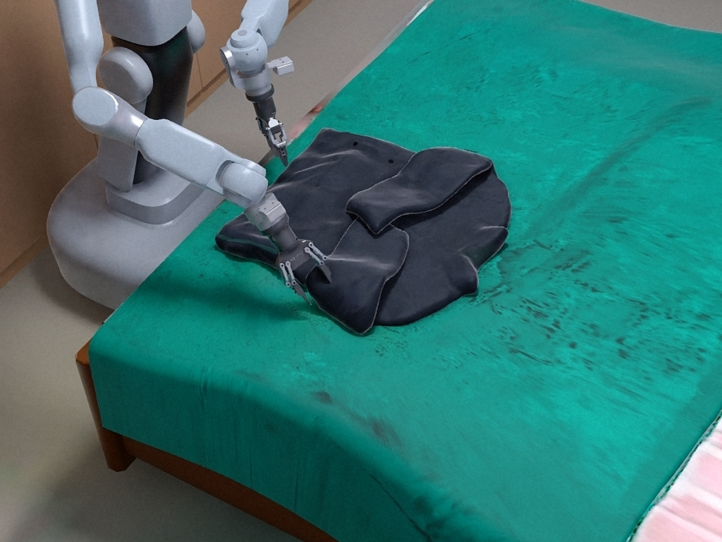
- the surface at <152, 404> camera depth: 2.9 metres
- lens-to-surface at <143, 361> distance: 2.9 metres
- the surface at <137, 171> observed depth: 3.5 metres
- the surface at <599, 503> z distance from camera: 2.5 metres
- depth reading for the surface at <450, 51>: 3.6 metres
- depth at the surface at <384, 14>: 4.7 metres
